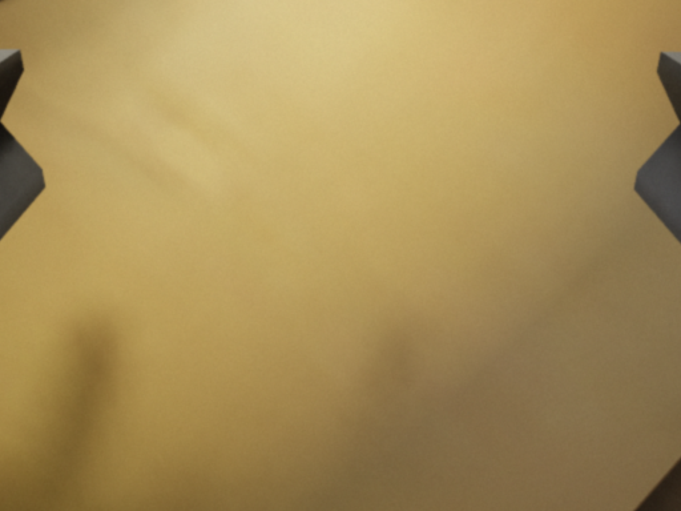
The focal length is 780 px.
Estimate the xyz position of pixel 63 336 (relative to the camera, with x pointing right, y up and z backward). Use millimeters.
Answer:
(-93, -27, -259)

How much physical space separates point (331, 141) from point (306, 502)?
12.8 cm

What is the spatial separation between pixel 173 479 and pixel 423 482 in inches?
3.52

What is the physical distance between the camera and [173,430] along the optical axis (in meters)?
0.268

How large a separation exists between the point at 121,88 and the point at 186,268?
0.063 m

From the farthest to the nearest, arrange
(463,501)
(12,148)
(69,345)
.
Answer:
(463,501) > (69,345) > (12,148)

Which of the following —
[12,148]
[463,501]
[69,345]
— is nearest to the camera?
[12,148]

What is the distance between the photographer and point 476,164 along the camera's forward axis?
27.3 centimetres

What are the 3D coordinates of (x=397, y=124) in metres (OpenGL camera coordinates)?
(0.019, 0.045, -0.267)

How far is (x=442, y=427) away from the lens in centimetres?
28.2

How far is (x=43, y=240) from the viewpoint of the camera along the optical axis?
255mm

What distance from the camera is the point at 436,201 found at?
0.893 ft

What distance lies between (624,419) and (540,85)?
128 millimetres

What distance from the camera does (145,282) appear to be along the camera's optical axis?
10.27 inches

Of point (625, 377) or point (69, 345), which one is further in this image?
point (625, 377)

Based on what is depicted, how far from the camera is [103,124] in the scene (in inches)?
9.97

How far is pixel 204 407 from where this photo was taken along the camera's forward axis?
0.269 meters

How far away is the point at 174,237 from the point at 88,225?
0.028m

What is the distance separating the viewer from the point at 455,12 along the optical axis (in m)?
0.266

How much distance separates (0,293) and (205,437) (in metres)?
0.084

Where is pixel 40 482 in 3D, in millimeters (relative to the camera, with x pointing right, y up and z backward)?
(-102, -77, -263)

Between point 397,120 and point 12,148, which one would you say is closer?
point 12,148

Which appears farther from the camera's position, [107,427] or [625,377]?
[625,377]
